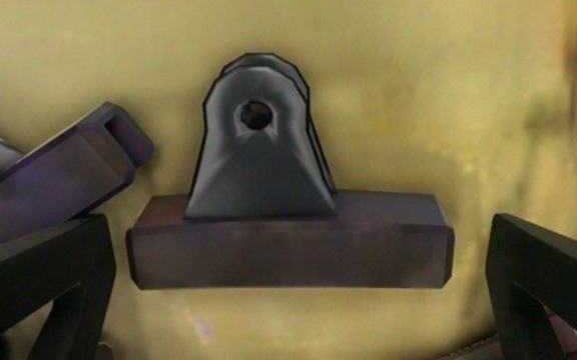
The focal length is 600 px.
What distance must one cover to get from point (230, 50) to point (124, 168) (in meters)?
0.029

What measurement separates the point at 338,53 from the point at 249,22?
0.68 inches

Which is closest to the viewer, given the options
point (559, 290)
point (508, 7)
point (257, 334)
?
point (559, 290)

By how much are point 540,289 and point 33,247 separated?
0.076 m

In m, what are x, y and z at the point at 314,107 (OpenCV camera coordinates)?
(0.005, -0.014, 0.116)

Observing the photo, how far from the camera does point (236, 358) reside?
148 millimetres

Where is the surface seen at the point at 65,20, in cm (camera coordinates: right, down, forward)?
(-4.1, -2.9, 11.1)

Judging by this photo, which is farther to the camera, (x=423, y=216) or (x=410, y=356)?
(x=410, y=356)

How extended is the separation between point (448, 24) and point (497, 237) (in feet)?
0.133

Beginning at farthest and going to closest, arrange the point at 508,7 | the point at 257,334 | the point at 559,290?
the point at 257,334 → the point at 508,7 → the point at 559,290

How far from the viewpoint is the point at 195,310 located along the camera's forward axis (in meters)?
0.142

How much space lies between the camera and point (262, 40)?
0.111 m

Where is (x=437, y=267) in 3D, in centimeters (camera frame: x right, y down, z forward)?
(2.8, 1.6, 11.1)

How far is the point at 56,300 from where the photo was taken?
108 millimetres

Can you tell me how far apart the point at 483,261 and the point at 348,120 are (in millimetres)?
46

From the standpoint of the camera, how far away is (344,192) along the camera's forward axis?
121 mm

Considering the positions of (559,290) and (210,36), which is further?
(210,36)

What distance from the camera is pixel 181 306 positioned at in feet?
0.464

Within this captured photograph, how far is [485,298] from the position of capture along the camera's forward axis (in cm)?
13.7

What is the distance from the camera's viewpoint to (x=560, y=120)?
0.115 m

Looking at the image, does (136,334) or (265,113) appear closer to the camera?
(265,113)

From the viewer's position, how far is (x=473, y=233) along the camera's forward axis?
0.128 metres
